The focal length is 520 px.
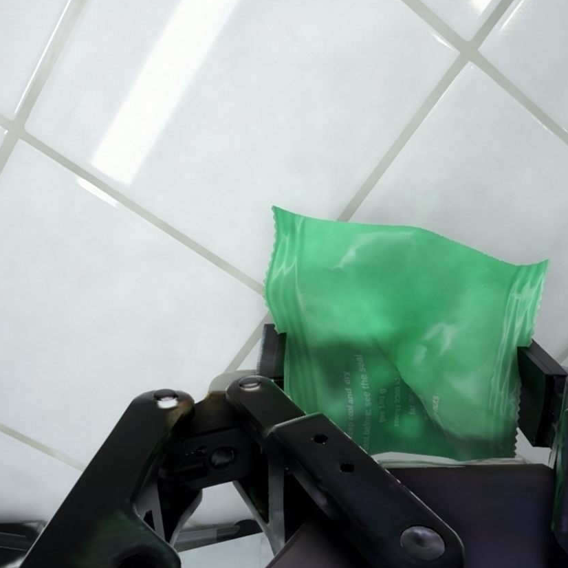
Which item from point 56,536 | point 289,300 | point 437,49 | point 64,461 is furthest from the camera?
point 64,461

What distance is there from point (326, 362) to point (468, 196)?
0.289 ft

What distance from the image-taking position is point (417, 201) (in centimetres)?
19.3

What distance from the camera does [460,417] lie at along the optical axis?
0.15m

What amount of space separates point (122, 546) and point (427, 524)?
4.5cm

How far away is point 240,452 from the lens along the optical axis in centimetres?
11.7

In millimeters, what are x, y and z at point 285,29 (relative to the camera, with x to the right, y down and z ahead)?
(1, -83, 176)

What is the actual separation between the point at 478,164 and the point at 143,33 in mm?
123

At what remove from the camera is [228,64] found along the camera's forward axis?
179mm

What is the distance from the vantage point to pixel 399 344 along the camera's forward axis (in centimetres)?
14.9

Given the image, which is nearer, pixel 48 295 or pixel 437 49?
pixel 437 49

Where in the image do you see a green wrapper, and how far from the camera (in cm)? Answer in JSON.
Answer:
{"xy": [382, 323], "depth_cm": 14.7}

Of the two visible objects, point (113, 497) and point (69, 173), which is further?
point (69, 173)

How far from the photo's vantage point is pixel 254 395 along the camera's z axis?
0.11m

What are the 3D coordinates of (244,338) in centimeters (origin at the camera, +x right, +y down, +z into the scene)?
(-1.6, 2.3, 21.3)

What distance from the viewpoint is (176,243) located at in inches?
7.88

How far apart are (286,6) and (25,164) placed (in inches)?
4.14

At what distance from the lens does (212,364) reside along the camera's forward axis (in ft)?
0.71
